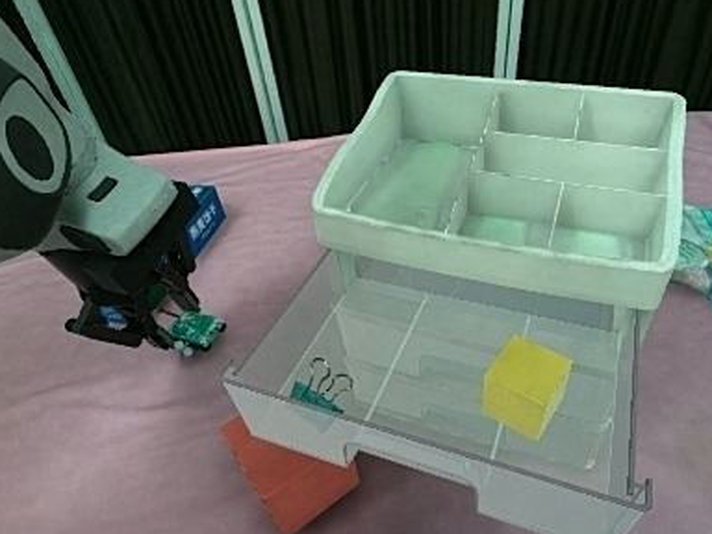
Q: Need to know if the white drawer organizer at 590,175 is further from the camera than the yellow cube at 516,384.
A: Yes.
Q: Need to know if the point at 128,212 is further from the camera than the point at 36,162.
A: Yes.
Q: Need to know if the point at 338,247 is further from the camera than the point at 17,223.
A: Yes.
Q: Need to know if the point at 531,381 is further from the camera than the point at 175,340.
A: No.
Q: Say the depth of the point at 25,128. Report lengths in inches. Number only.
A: 10.6
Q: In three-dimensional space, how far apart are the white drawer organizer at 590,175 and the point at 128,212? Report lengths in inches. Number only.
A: 12.2
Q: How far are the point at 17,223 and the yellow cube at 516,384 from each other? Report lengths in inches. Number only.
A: 10.2
